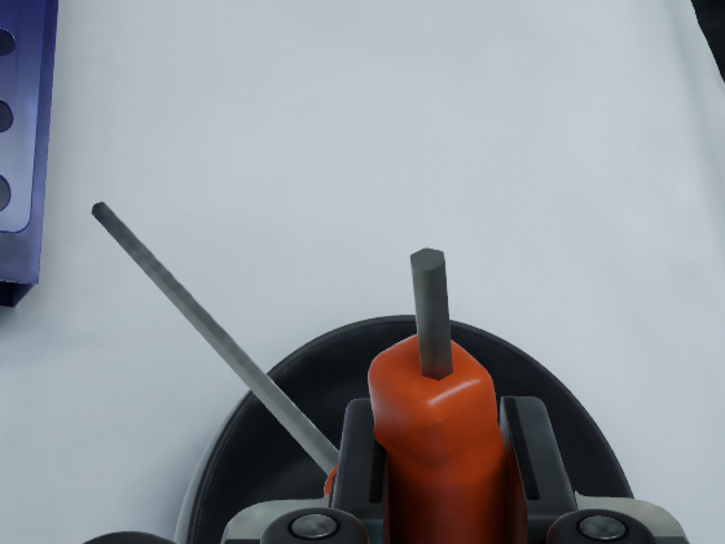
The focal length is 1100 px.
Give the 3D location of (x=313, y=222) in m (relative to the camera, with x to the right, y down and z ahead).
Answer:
(-0.019, -0.019, 0.431)

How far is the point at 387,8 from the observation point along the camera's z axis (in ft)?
1.52

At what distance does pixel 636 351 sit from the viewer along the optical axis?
464 mm

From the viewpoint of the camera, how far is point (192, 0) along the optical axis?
0.43 metres

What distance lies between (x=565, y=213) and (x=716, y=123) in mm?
105

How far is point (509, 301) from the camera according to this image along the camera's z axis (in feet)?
1.51

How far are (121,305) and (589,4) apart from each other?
264 mm

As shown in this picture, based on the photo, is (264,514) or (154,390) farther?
(154,390)

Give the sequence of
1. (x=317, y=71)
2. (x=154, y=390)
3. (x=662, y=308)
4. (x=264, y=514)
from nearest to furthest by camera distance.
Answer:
(x=264, y=514)
(x=154, y=390)
(x=317, y=71)
(x=662, y=308)

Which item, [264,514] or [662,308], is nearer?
[264,514]

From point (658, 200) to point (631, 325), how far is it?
0.07 m

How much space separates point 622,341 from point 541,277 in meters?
0.04

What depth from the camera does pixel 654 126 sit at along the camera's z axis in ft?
1.67

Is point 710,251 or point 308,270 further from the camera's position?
point 710,251

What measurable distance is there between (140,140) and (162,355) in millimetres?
80

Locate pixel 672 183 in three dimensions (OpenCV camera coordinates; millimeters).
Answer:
(143, -41, 504)

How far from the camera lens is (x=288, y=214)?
426 mm

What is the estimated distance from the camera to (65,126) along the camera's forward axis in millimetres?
392

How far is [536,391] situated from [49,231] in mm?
180

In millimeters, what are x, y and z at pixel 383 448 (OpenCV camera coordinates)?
(3, 23, 145)

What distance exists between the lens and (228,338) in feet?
0.72

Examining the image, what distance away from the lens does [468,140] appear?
46.7 cm

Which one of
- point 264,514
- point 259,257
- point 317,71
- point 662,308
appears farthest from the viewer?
point 662,308
